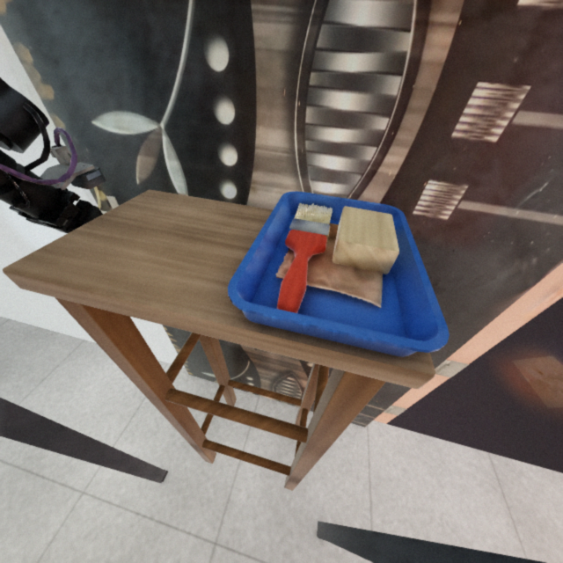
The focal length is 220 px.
### farther from camera: the wooden sanding block @ (374, 232) than the brush @ (292, 291)? Yes or no?
Yes

### farther from camera: the spot at pixel (418, 244) than the spot at pixel (79, 288)? Yes or no?
Yes

### farther from camera: the spot at pixel (347, 362) than the spot at pixel (552, 204)? Yes or no?
No

### farther from camera: the spot at pixel (95, 338) than the spot at pixel (100, 113)? Yes or no?
No

